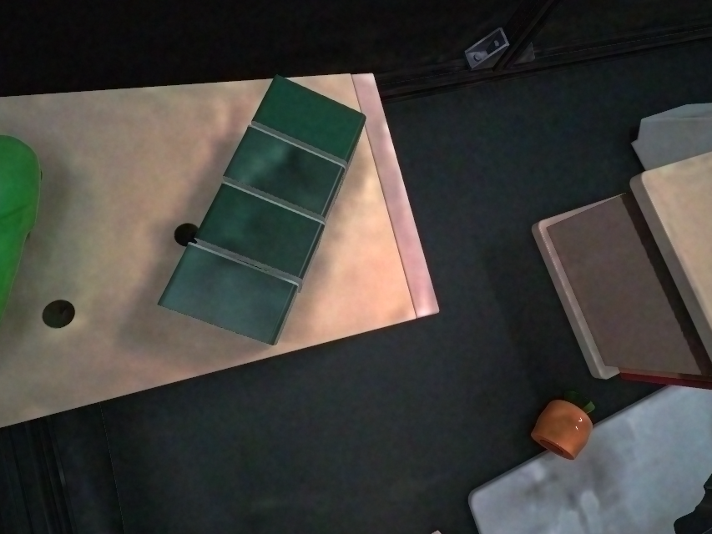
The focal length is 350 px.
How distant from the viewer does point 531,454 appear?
0.927ft

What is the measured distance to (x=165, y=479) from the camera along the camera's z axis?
23.6 cm

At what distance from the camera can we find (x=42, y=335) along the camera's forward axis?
132 millimetres

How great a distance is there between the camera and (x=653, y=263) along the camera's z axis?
0.233 meters

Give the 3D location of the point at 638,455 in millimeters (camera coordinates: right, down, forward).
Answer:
(240, 160, 291)

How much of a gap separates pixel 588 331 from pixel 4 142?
0.382 meters

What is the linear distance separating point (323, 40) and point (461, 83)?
0.148 metres

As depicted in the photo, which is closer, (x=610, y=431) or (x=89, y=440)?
(x=89, y=440)

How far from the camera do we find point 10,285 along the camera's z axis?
125 mm

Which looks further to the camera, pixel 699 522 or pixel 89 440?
pixel 89 440

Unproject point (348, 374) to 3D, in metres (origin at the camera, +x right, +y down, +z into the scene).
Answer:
(-0.005, 0.082, 0.270)

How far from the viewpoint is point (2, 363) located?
128 mm

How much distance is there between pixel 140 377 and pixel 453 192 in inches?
10.74

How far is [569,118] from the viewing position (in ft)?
1.184

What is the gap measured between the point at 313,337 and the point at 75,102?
139mm

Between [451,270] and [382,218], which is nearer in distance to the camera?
[382,218]

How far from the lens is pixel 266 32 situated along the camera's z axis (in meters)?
0.240
